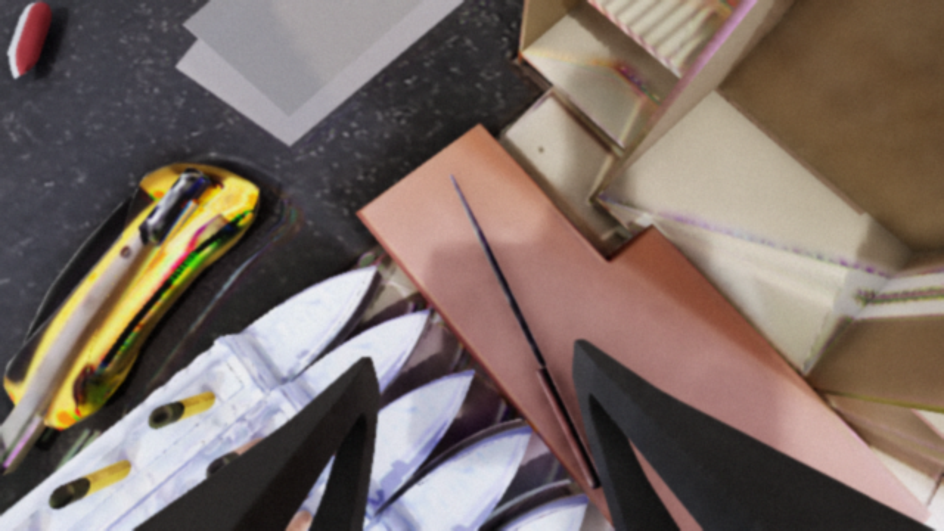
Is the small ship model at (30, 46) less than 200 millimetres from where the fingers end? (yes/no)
no

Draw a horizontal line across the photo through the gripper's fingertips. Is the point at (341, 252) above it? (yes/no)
yes

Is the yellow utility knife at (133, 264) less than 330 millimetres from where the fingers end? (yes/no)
yes

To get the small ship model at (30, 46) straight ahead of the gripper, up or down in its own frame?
up

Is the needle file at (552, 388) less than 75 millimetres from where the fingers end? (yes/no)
yes

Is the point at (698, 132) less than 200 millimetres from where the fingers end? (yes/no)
yes

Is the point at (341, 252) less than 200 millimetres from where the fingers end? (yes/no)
yes

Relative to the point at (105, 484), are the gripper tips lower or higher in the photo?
higher

